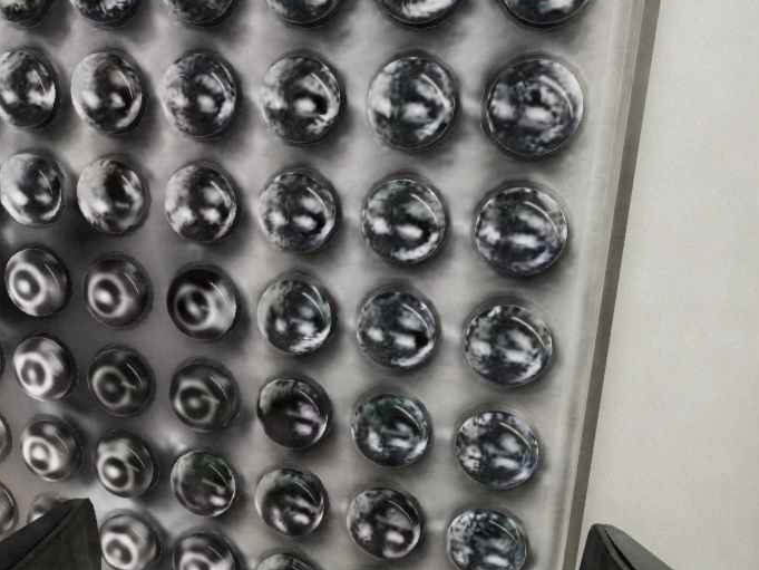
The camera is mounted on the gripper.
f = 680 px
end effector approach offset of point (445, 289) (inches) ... 1.7
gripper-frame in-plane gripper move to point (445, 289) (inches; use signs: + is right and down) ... (0.7, -0.8)
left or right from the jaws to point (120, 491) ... left
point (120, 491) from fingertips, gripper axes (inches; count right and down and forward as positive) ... (-2.0, 1.3, 1.9)
